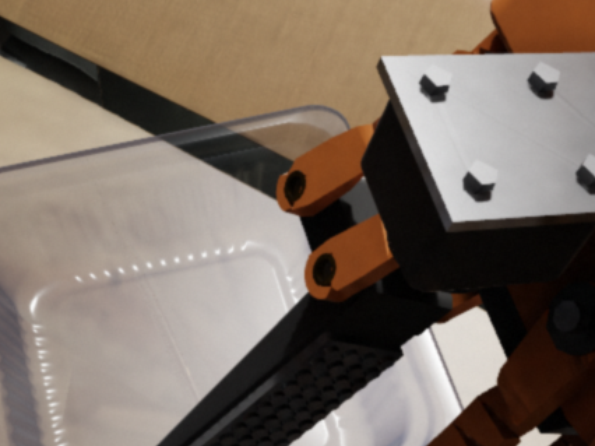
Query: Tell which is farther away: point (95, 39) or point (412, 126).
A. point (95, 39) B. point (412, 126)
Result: A
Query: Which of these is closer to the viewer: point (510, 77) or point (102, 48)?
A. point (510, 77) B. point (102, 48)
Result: A
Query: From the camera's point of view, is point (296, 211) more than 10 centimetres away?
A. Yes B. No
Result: A
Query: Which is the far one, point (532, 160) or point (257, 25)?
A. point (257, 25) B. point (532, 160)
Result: A
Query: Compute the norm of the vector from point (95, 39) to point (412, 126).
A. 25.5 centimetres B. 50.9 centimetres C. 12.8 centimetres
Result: B
